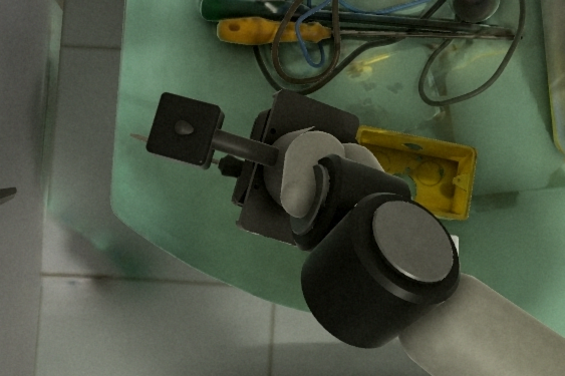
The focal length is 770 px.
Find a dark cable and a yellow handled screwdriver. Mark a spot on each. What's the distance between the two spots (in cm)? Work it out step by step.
Dark cable: at (454, 101), depth ≈ 66.9 cm
Yellow handled screwdriver: at (254, 31), depth ≈ 70.1 cm
Offset in the image plane ≈ 18.6 cm
Depth offset = 70.1 - 66.9 = 3.2 cm
Straight-line distance = √(offset in the image plane² + depth offset²) = √(18.6² + 3.2²) = 18.9 cm
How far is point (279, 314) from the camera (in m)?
1.47
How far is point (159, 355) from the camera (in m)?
1.47
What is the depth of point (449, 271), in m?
0.37
